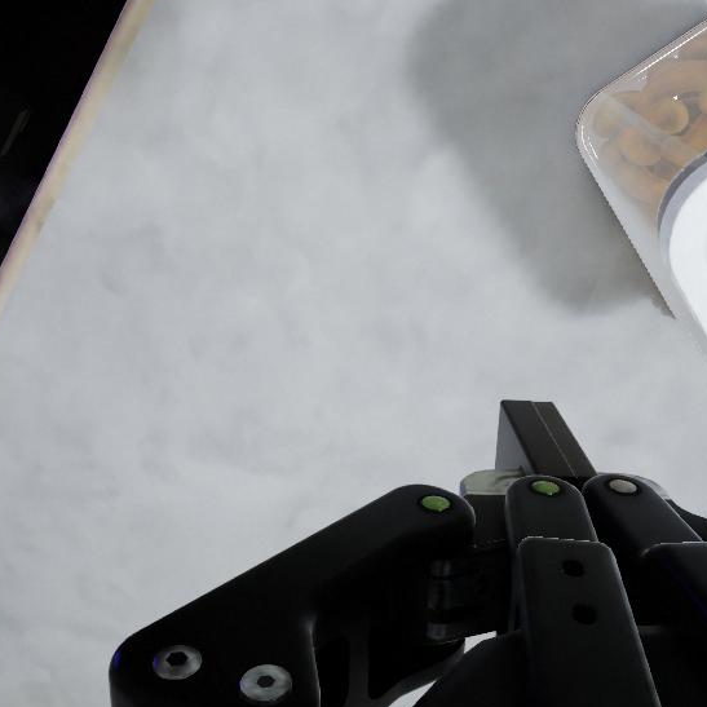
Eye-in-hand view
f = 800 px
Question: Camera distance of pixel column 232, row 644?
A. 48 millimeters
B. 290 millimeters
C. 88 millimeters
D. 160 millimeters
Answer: C.

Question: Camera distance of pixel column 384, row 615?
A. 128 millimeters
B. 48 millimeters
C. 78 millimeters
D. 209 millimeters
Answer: A.

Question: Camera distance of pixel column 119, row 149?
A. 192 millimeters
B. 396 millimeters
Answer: B.

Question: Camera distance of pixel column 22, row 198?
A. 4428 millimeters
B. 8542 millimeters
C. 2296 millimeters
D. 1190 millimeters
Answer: D.

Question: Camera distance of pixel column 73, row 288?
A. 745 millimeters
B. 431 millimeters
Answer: B.

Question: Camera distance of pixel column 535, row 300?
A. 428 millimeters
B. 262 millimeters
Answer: A.

